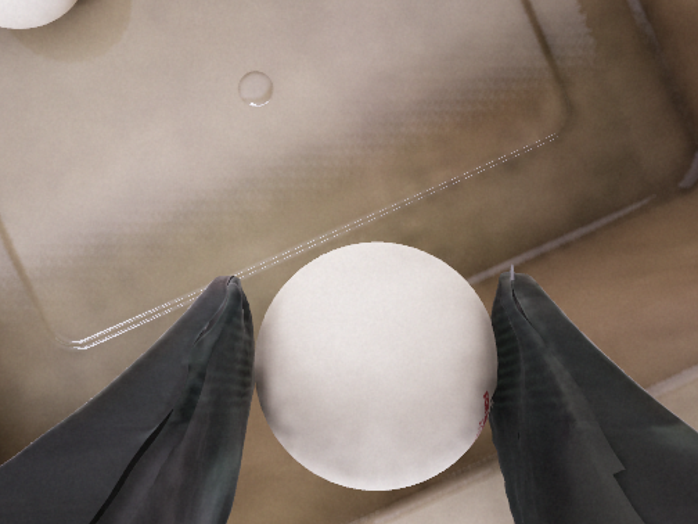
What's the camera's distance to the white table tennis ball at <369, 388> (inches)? 3.9 inches
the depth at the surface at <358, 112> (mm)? 219 millimetres
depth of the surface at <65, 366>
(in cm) 22.3 centimetres
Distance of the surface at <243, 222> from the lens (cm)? 22.0 centimetres
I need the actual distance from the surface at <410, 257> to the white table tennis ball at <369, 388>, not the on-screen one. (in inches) 0.9 inches
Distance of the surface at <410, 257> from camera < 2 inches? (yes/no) no
